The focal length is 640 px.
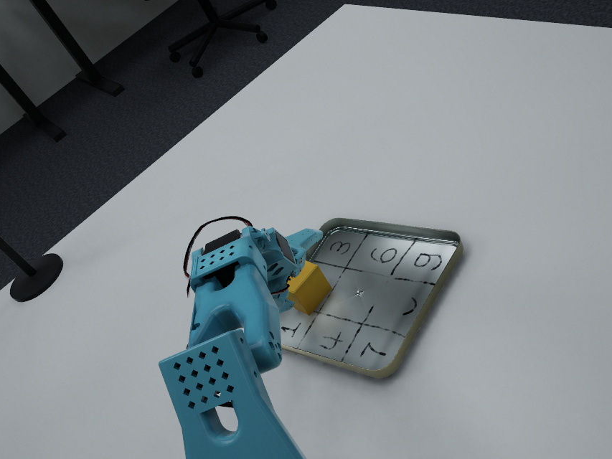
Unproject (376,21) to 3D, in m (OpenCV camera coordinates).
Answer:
(0.120, -0.355, 1.094)

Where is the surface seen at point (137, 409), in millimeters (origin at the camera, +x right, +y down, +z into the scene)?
(-182, 193, 689)

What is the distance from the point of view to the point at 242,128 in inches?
40.57

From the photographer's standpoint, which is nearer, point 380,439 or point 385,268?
point 380,439

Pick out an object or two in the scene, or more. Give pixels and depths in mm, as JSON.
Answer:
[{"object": "silver metal tray lid", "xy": [377, 317], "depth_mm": 633}]

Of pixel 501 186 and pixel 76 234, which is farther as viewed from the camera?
pixel 76 234

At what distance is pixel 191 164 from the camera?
1019 mm

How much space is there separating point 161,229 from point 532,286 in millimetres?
539

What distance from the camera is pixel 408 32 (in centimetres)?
101.9

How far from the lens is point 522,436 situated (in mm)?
491

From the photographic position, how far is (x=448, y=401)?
53.9cm

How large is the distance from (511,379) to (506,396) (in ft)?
0.053

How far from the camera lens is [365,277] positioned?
26.70 inches

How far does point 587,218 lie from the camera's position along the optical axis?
0.610 m

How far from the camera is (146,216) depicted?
38.09 inches

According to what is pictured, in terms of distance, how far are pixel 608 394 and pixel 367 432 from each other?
0.195 metres

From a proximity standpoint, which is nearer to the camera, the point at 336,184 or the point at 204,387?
the point at 204,387

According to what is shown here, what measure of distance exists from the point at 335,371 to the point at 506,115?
15.02 inches
